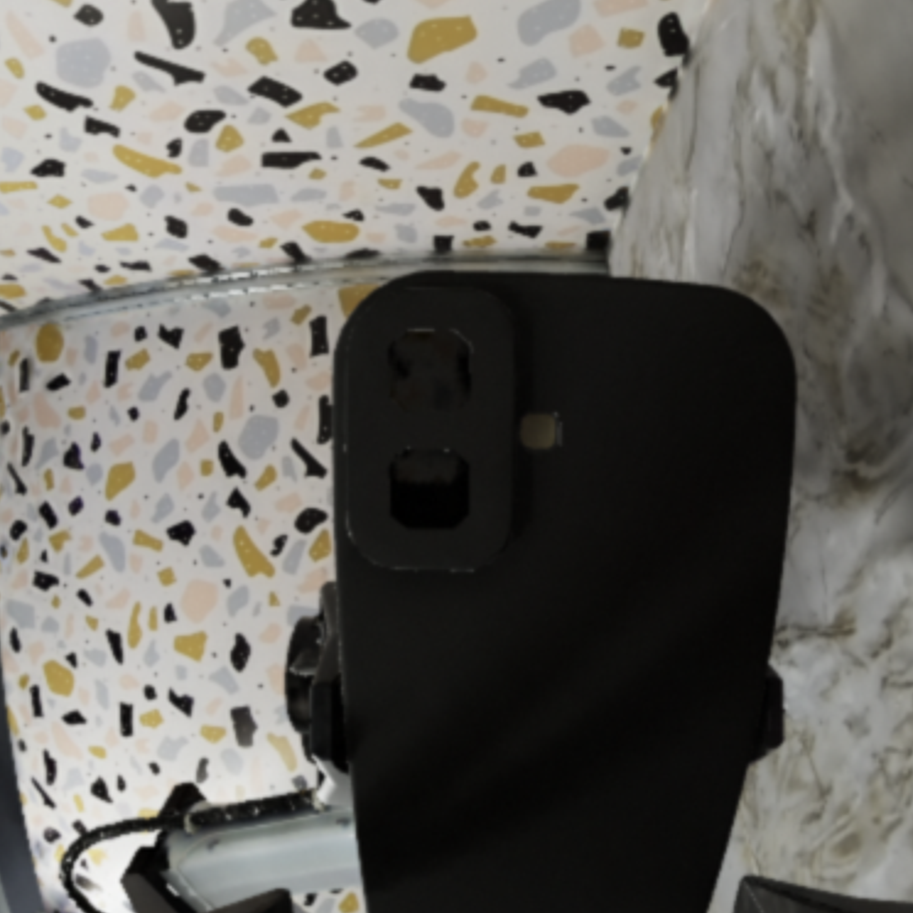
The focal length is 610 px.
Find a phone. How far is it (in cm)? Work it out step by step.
Location: (443, 369)
Edge pixels: (390, 371), (471, 371)
Size in pixels = 471 - 390 = 81 px
Physical size ≈ 1.2 cm
Depth = focal length · physical size / size in pixels = 610 · 1.2 / 81 = 9.0 cm
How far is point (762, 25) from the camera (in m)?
0.239
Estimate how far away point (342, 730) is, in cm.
10.6
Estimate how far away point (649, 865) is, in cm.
10.6
